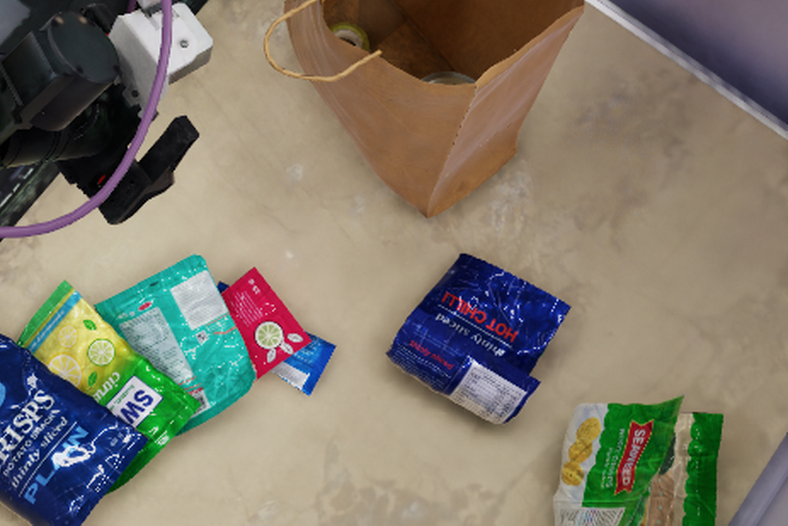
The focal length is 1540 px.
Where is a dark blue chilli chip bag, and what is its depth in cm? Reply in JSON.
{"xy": [484, 337], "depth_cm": 142.8}
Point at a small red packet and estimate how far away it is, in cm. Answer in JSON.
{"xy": [271, 317], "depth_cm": 143.1}
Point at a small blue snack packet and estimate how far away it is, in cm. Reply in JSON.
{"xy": [310, 368], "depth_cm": 143.7}
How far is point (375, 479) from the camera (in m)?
1.42
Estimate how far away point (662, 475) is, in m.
1.40
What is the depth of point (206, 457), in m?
1.42
